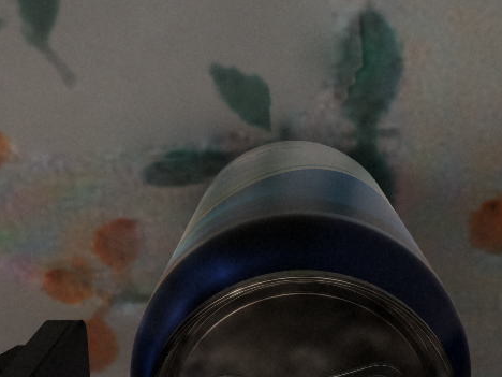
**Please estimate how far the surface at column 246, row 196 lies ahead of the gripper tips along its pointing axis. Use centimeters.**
~1.0 centimeters

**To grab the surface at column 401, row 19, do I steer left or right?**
right

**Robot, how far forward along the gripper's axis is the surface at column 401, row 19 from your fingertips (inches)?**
~3.7 inches

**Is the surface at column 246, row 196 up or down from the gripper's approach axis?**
up

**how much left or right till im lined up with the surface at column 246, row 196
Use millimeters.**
left: 11 millimeters

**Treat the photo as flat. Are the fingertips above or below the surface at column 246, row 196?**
below

